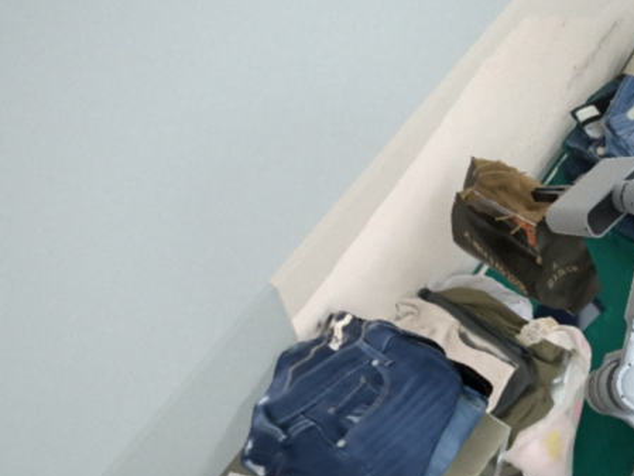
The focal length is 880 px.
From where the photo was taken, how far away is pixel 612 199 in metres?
1.267

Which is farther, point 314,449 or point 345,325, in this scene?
point 345,325

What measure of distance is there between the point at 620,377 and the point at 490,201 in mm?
509

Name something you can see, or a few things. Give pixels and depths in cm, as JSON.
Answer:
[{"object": "jeans", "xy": [356, 408], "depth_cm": 127.0}, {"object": "folded olive garment", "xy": [540, 362], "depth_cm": 159.1}]

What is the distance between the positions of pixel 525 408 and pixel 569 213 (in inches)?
17.36

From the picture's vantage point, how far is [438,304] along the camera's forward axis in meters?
1.695

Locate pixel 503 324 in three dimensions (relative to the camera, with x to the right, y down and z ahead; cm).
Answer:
(35.3, 16.3, 165.8)

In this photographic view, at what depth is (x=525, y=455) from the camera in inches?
60.76

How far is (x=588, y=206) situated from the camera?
1.255 m

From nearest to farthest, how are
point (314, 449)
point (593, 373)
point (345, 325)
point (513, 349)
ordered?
1. point (593, 373)
2. point (314, 449)
3. point (345, 325)
4. point (513, 349)

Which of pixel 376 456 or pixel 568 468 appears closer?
pixel 376 456

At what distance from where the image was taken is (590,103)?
1904 mm

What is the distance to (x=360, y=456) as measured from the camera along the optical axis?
123.9 centimetres

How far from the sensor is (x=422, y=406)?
1272 mm

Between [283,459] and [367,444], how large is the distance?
0.126 meters

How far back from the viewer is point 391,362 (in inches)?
51.55

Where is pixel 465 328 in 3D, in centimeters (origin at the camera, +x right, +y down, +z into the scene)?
(27.9, 17.0, 164.8)

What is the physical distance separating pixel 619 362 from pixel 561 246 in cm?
37.3
